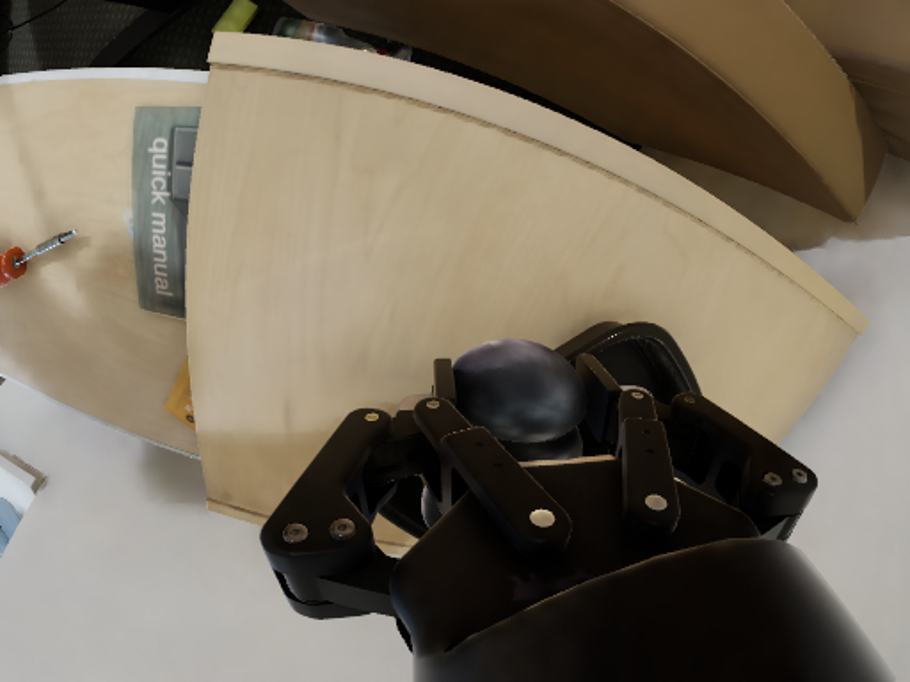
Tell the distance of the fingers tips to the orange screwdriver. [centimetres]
The orange screwdriver sits 42.1 centimeters from the gripper's fingertips.
